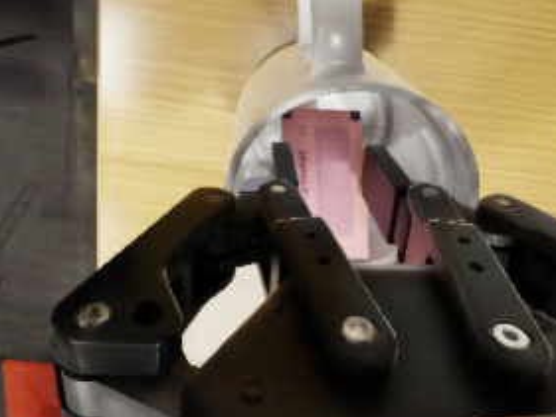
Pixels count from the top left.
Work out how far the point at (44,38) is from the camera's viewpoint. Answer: 36.3 inches.
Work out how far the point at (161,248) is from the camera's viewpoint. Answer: 3.8 inches.
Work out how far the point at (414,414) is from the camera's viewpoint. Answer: 2.9 inches.
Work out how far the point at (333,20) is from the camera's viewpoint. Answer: 5.0 inches.
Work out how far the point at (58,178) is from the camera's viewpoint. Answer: 44.4 inches.
